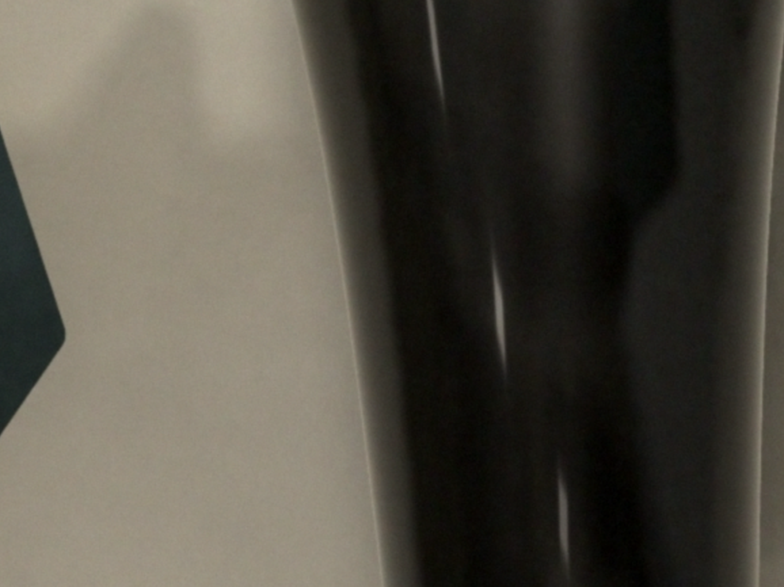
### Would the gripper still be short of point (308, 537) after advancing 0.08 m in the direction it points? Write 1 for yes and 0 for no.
0

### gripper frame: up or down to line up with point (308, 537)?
Down

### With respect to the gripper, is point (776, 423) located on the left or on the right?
Right

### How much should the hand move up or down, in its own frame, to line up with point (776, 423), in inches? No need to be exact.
Down 3 in

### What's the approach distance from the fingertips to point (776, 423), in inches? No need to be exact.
2 in

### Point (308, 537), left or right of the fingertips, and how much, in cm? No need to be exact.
Left 4 cm

